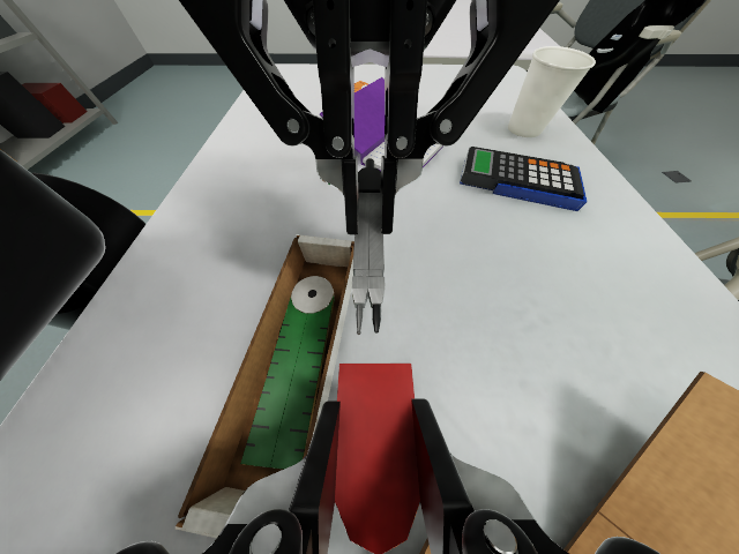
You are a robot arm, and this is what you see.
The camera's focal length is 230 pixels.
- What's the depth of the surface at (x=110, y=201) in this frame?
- ~24.2 cm
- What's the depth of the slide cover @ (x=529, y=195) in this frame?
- ~27.1 cm
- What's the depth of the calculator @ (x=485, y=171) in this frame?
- ~27.9 cm
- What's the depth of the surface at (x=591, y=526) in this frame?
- ~11.8 cm
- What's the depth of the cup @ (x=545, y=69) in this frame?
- ~28.5 cm
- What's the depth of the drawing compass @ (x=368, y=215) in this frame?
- ~13.3 cm
